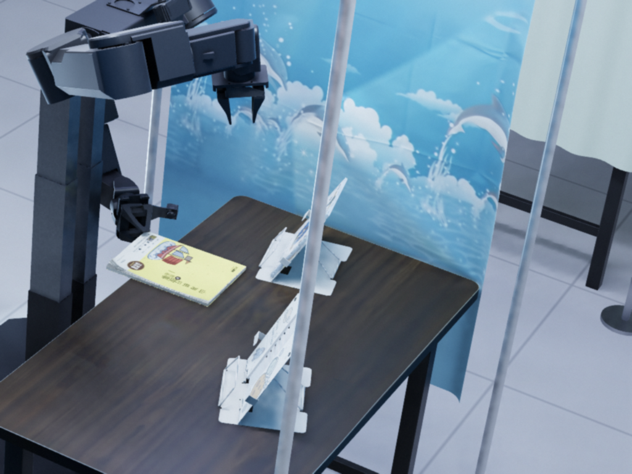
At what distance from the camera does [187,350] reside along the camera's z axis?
11.346 ft

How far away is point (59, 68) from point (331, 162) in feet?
2.789

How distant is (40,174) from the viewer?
3.669m

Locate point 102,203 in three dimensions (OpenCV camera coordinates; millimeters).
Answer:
(-470, -73, 3929)

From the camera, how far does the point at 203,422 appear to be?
3.271 metres

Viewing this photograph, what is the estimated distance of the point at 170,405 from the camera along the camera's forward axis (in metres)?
3.302

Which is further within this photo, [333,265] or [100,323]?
[333,265]

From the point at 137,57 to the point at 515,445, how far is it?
6.441 feet

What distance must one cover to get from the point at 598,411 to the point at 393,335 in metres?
1.316

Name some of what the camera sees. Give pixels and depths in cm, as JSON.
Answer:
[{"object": "yellow book", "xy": [149, 260], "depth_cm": 370.0}]

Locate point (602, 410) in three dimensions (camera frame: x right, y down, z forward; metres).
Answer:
(0.760, 0.461, 4.740)

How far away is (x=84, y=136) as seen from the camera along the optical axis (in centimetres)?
369.6

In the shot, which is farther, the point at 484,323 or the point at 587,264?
the point at 587,264

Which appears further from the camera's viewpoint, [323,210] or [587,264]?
[587,264]

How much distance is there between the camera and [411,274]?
3796 millimetres

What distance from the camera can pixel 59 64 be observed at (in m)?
3.193

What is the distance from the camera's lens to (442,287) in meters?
3.767

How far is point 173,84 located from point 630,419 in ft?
6.969
